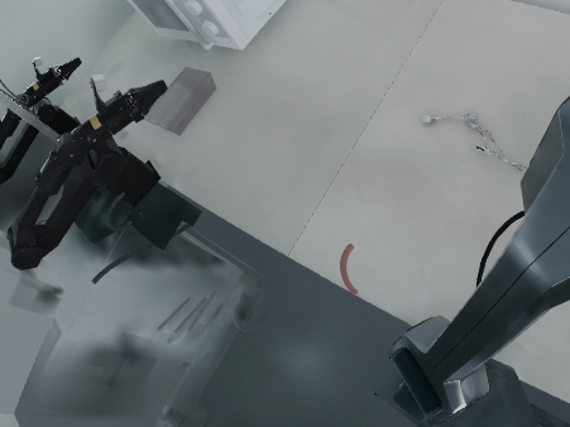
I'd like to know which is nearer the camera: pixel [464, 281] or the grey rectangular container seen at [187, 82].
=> pixel [464, 281]
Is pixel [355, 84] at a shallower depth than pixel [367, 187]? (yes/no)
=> no
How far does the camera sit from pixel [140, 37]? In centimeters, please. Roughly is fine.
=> 130 centimeters
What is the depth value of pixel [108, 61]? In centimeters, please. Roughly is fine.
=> 135 centimeters
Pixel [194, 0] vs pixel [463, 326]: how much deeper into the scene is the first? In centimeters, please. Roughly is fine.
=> 57 centimeters
